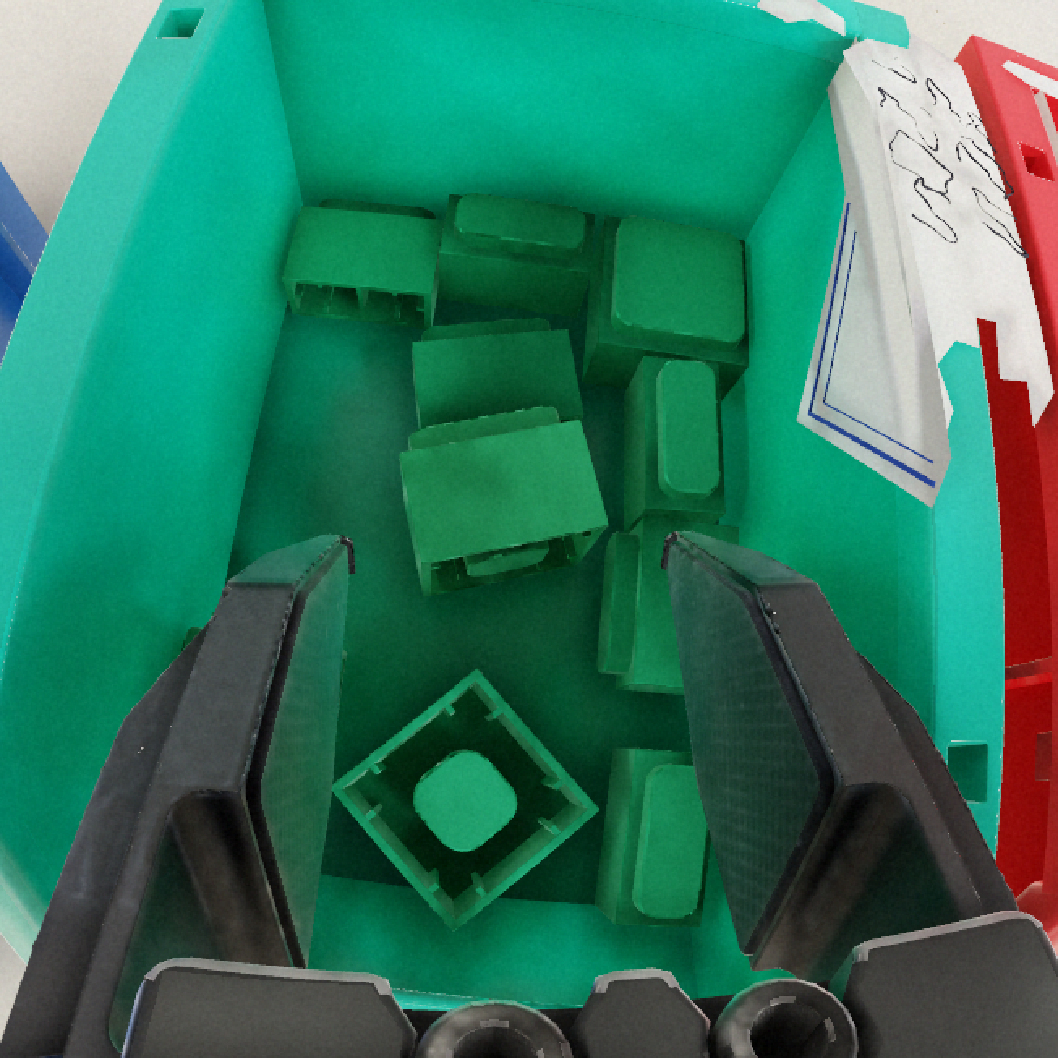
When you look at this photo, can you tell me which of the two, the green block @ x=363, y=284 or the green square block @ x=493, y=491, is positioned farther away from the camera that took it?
the green block

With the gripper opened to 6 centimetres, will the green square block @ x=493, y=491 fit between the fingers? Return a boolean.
true

